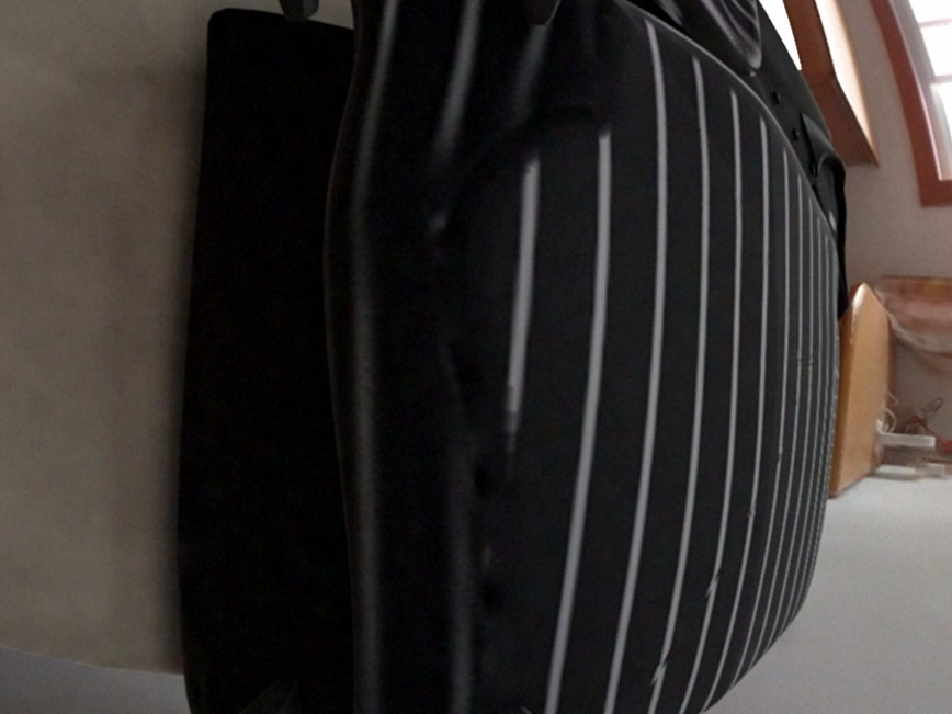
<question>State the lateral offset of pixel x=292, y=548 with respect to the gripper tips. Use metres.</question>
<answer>Around 0.018 metres left.</answer>
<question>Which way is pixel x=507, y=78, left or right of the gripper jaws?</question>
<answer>right</answer>
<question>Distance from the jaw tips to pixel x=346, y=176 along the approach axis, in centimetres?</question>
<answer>Roughly 1.0 centimetres ahead of the tips.</answer>
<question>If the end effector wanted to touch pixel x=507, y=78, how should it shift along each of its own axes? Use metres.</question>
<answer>Go 0.019 metres right, 0.108 metres up and 0.006 metres forward.</answer>
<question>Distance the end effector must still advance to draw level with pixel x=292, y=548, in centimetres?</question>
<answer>1.2 centimetres more.</answer>
